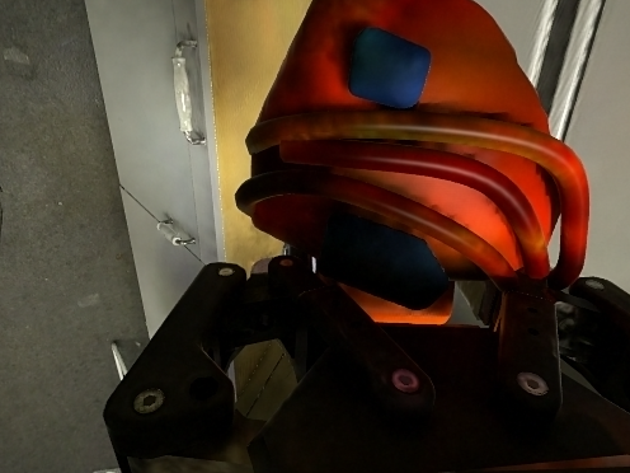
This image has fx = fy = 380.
Q: the depth at pixel (530, 431)? Measure in inches.
A: About 2.8 inches.
Q: depth check: pixel (202, 68) vs pixel (361, 151), which is farther
A: Pixel (202, 68) is further.
Q: How far away from the viewer does pixel (423, 98) sit? Measure in inches.
A: Roughly 3.6 inches from the viewpoint.
Q: i need the depth for pixel (485, 31)
Measure in inches.
A: Pixel (485, 31) sits about 3.5 inches away.
Q: At what distance from the camera does pixel (423, 92) appear? Measure in inches.
A: Its depth is about 3.6 inches.
